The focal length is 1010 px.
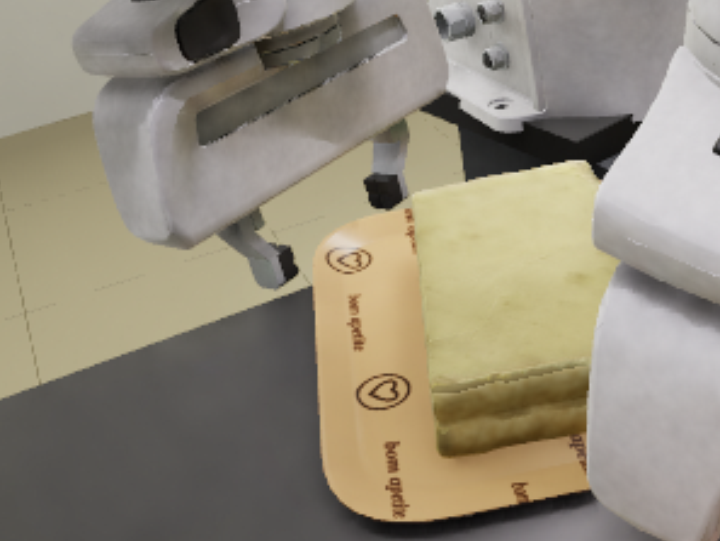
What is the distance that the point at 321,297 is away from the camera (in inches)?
19.04

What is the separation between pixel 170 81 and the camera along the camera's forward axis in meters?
0.424

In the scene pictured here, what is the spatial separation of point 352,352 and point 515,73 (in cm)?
24.1

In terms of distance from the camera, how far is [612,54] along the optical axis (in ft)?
1.849

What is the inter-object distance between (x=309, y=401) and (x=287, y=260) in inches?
3.61

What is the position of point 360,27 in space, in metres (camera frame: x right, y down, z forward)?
(0.000, -0.122, 0.502)

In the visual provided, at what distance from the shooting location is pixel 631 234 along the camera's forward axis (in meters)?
0.239

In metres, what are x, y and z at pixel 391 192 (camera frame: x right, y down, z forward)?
(0.018, -0.042, 0.547)

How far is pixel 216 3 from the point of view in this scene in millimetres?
421

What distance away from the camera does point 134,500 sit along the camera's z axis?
0.401m

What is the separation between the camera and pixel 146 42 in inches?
16.06

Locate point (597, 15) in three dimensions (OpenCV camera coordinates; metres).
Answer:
(0.135, -0.145, 0.555)

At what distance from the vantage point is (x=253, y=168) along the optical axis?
466mm

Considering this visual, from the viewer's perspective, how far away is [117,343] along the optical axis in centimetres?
202.8
